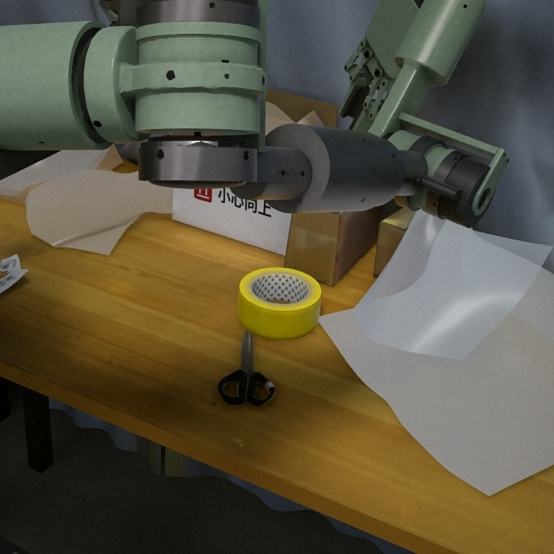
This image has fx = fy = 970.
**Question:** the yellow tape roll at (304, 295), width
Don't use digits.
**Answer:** Eleven centimetres.

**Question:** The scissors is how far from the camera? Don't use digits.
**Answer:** One hundred twenty-two centimetres.

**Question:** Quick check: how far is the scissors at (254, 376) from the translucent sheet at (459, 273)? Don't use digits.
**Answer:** Twenty-nine centimetres.

